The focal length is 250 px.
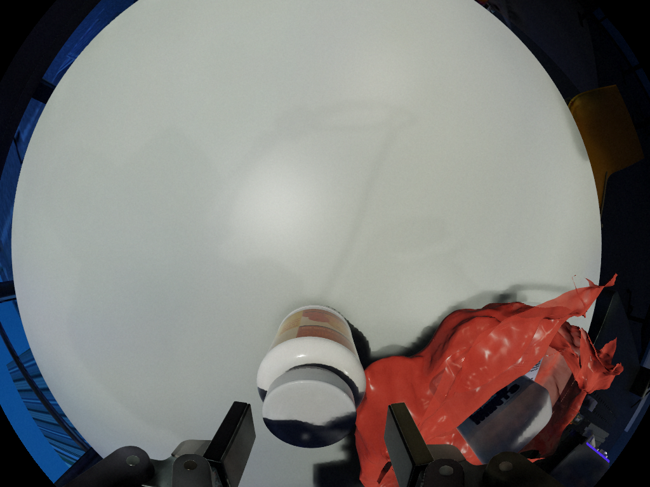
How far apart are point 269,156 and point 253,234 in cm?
6.0

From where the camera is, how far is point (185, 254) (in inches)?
7.07

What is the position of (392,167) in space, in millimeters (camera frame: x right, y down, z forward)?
(52, -59, 181)

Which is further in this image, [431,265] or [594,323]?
[594,323]

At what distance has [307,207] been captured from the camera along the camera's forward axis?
18.1 centimetres

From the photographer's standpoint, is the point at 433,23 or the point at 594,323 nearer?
the point at 433,23

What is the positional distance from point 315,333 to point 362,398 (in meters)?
0.04

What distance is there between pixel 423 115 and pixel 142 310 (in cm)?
30.2

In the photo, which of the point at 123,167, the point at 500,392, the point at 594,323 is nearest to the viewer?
the point at 500,392

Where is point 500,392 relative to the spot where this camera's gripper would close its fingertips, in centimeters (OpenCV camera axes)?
(11.5, 1.8, 2.0)

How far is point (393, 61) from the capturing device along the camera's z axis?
181 mm

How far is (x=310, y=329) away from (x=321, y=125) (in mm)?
148

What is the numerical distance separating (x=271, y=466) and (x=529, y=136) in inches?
17.16

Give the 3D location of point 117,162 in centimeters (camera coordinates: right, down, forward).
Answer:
(-20.6, -8.0, 17.8)

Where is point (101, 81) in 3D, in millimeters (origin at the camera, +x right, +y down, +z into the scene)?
(-285, -207, 177)

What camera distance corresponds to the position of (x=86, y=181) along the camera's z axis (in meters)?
0.18

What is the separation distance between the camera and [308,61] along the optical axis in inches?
7.10

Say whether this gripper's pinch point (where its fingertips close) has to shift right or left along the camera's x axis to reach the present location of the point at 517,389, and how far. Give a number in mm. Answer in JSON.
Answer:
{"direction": "right", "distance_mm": 122}

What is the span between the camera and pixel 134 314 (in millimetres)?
179

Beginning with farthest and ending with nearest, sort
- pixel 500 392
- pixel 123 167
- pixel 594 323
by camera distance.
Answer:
pixel 594 323 → pixel 123 167 → pixel 500 392

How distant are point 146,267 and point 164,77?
0.19 meters

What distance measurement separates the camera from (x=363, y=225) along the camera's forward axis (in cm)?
18.1

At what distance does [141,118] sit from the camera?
178 mm

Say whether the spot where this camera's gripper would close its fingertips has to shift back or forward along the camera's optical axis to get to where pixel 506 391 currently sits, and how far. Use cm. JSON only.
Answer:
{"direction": "forward", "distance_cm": 1.7}

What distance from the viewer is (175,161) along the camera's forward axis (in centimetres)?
17.9

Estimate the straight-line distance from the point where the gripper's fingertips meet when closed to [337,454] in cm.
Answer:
15.6
